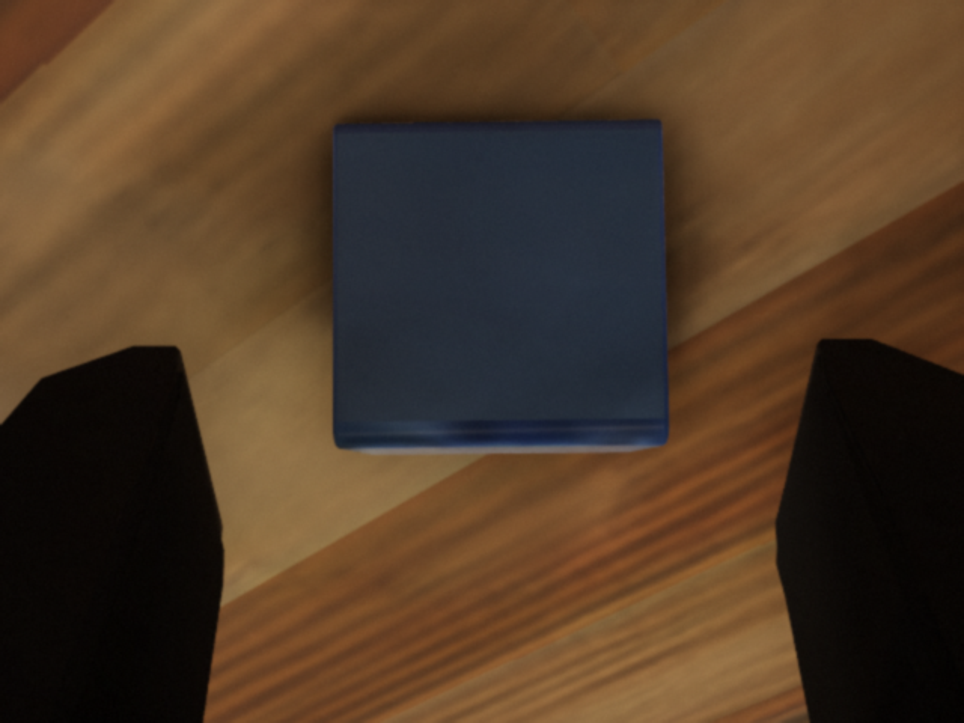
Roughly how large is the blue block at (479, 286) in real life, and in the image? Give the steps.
Physical size ~ 2.9 cm
Edges: (332, 288), (665, 285)
Apparent size = sqrt((665 - 332)**2 + (288 - 285)**2) = 333 px
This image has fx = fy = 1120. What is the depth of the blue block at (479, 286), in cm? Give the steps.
Depth = focal length * physical size / apparent size = 1120 * 2.9 / 333 = 9.8 cm
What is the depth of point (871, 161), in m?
0.10
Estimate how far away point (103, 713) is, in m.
0.06
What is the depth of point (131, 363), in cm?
8.2
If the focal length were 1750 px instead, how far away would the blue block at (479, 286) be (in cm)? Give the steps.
Depth = focal length * physical size / apparent size = 1750 * 2.9 / 333 = 15.2 cm
